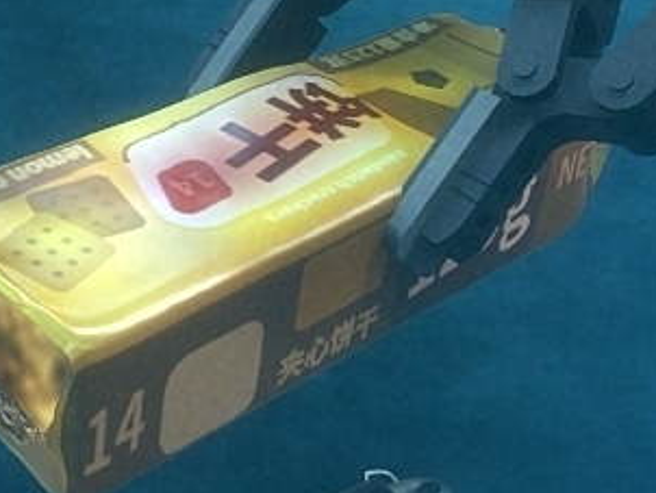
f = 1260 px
**Give me the depth of the spot at pixel (90, 142). No need to be exact.**
Roughly 10 in.

**Kindly provide the distance between the yellow snack packet at pixel (96, 320) and the spot at pixel (124, 233). No need to be exact.**
Roughly 1 in.

**What depth would a depth sensor at the camera report for the spot at pixel (124, 233)? No need to be exact.**
Roughly 9 in.

**Let me know whether the spot at pixel (474, 20) is farther from the camera than 14 in.**
Yes.

**How far into the scene is the yellow snack packet at pixel (96, 320), counting from the camera? No need to be exact.**
Roughly 8 in.

**Please compute the straight-line distance between the spot at pixel (459, 331) and the spot at pixel (352, 96). No need to be exact.**
Roughly 4 in.

